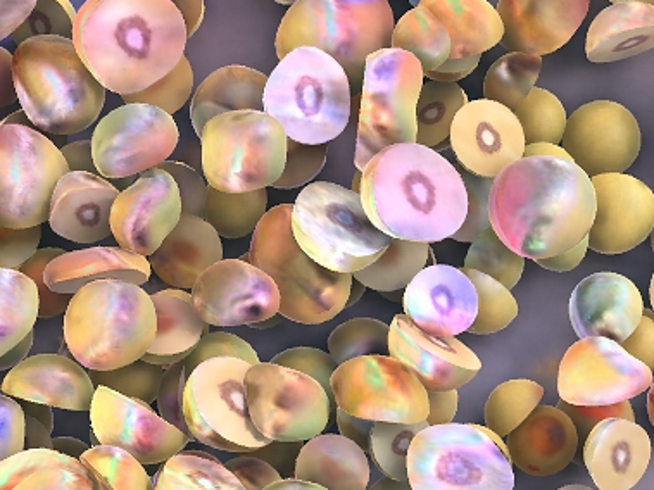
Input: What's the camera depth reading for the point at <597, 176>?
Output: About 1.97 metres.
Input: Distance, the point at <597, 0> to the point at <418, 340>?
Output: About 0.29 metres.
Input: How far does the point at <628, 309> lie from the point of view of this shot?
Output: About 1.95 metres.
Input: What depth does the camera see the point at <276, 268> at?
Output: About 1.94 metres.
